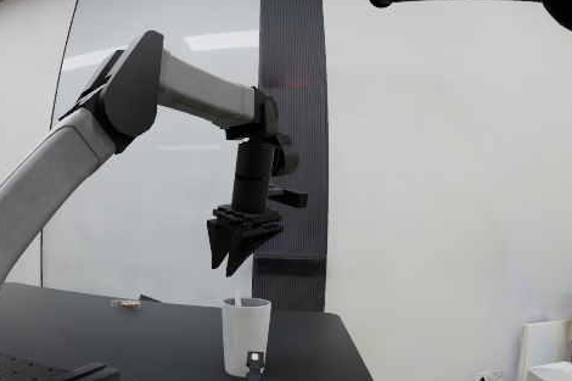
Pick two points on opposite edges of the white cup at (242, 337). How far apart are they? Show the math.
True size ≈ 7.6 cm
Endpoints: (222, 337), (267, 337)
Size in pixels = 267 − 222 = 45 px
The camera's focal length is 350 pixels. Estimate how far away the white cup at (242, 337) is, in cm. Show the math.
Distance from the camera = focal length × true size / size in pixels = 350 × 7.6 / 45 = 59.1 cm
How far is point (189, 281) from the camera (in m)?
1.532
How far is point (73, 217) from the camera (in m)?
1.651
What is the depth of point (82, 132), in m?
0.281
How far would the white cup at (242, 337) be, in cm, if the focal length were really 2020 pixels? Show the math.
Distance from the camera = focal length × true size / size in pixels = 2020 × 7.6 / 45 = 341.2 cm
